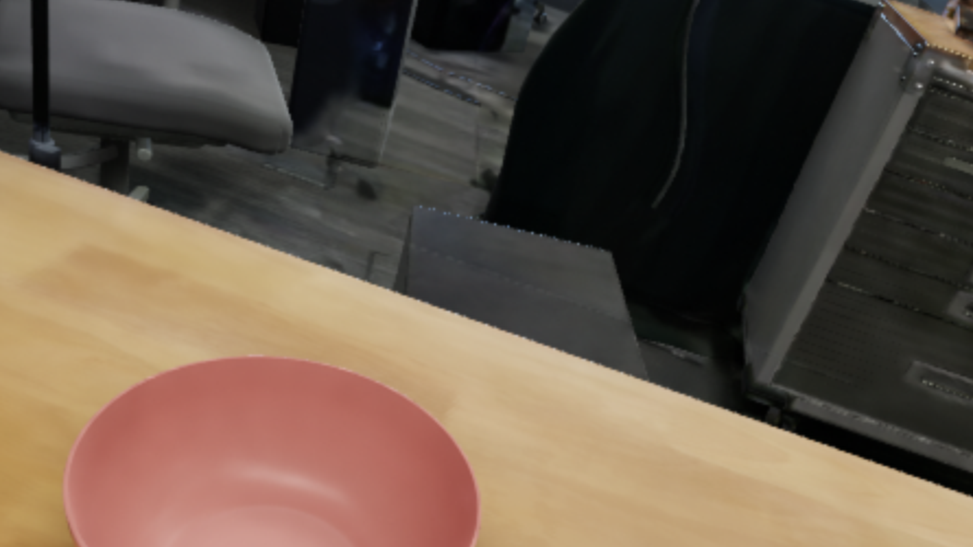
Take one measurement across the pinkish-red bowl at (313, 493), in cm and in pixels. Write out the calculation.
Actual size ~ 16.8 cm
Opposite edges: (68, 521), (480, 521)
Size in the image = 480 - 68 = 412 px
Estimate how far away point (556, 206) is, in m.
2.148
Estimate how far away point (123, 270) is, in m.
0.586
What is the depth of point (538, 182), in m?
2.130
